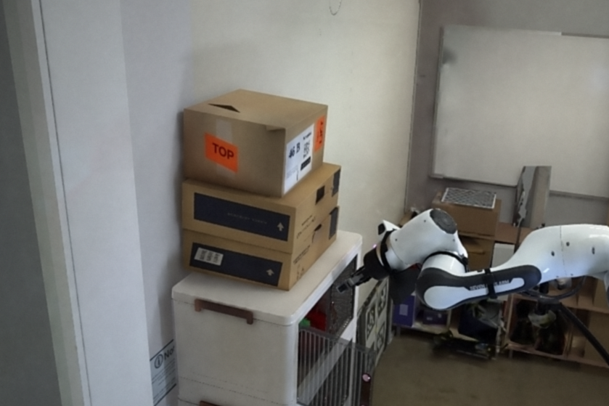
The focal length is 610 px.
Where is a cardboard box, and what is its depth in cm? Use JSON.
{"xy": [256, 149], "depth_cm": 129.3}
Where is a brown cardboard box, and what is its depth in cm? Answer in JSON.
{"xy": [289, 268], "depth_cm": 133.8}
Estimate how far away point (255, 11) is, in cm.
159.8
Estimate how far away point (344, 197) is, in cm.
260.1
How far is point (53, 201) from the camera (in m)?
0.836
